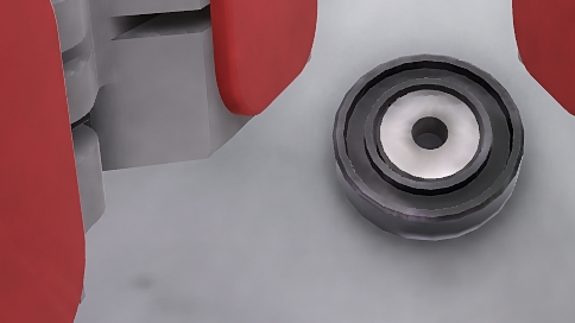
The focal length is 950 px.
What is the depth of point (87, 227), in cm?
9.9
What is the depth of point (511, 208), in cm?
16.8
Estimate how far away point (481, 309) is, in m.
0.158
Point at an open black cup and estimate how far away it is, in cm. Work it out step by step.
Location: (436, 203)
Endpoints: (333, 147), (523, 147)
Apparent span = 523 - 333 = 190 px
Real span ~ 3.3 cm
Distance from the camera = focal length * real span / apparent span = 950 * 3.3 / 190 = 16.5 cm
